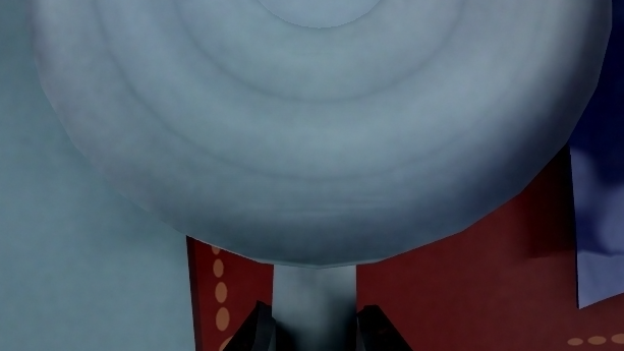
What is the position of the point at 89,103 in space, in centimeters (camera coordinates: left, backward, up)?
(2.7, -6.7, 0.9)

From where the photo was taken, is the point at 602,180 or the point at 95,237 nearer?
the point at 602,180

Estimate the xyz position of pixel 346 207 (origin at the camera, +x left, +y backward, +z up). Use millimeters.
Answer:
(-4, -65, -4)

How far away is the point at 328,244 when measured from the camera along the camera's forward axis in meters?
0.066

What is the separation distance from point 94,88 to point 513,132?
0.166 feet

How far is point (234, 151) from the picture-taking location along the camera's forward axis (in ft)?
0.220

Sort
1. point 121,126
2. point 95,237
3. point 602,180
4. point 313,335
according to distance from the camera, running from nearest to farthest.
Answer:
point 121,126, point 313,335, point 602,180, point 95,237

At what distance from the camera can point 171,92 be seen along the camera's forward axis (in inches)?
2.66

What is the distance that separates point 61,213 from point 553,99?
0.639ft

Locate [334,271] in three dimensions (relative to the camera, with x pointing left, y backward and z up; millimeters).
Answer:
(-4, -99, -17)

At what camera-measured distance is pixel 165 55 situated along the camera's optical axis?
6.8 centimetres

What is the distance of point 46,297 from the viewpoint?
22.5 centimetres

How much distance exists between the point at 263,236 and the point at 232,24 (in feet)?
0.086

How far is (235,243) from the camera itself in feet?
0.219

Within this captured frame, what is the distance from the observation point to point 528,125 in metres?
0.066

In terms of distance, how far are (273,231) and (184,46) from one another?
0.084ft

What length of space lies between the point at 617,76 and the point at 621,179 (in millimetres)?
26

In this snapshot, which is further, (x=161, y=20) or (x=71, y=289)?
(x=71, y=289)

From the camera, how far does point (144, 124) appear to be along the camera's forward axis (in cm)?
6.7

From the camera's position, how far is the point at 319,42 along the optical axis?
69 millimetres

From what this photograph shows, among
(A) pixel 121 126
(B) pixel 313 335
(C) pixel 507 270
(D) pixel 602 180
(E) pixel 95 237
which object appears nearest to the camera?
(A) pixel 121 126

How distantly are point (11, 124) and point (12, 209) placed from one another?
0.109 ft
